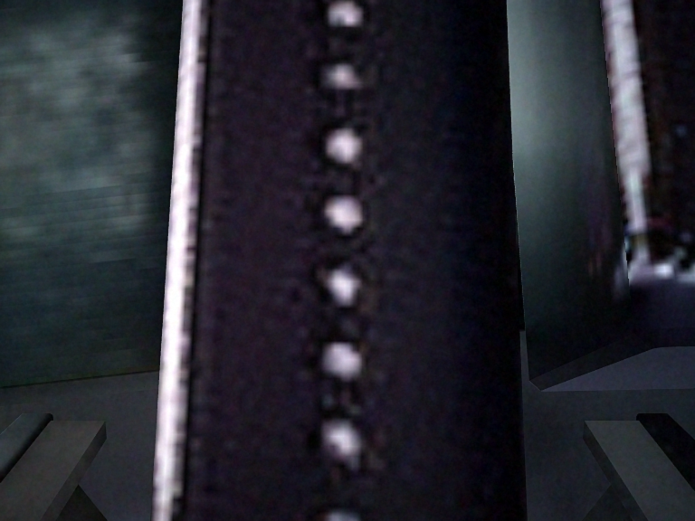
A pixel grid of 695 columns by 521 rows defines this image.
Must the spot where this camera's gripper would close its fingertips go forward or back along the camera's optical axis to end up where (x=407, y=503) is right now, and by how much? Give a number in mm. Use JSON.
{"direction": "back", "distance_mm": 23}

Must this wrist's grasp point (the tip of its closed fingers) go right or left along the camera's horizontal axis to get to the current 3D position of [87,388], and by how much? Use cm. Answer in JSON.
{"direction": "left", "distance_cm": 6.0}

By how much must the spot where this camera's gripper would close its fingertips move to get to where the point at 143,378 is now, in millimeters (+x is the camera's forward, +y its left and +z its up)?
(62, 45, 3)

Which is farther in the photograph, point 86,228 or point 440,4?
point 86,228

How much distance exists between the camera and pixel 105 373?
17.9 cm

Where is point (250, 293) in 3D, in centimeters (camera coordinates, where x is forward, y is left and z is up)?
(10.9, 1.3, -0.4)

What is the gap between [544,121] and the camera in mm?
159

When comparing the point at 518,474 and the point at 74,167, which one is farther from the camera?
the point at 74,167

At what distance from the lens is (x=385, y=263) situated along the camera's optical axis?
0.110 m

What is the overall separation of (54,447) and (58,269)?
0.275 ft

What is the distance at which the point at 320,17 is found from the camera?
11.9cm

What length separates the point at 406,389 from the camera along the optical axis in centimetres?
10.6

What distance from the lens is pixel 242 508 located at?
103 mm

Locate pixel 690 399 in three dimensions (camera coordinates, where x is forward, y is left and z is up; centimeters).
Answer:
(93.9, -38.5, -15.6)

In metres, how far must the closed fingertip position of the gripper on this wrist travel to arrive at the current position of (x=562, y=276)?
0.052

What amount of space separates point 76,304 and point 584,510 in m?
0.835

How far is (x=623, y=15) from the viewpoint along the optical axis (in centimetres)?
12.1

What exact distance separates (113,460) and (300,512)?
0.872m

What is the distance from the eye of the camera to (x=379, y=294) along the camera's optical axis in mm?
109

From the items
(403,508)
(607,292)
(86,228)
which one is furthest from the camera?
(86,228)

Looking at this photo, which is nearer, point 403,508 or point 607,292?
point 403,508

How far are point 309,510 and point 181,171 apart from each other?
0.157 ft

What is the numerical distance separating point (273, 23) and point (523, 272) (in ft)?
0.279

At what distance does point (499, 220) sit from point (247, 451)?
0.148 ft

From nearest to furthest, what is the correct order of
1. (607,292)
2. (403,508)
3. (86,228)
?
(403,508) < (607,292) < (86,228)

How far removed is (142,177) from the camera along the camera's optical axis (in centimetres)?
18.9

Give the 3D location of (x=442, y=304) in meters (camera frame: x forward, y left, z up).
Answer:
(0.109, -0.012, -0.006)
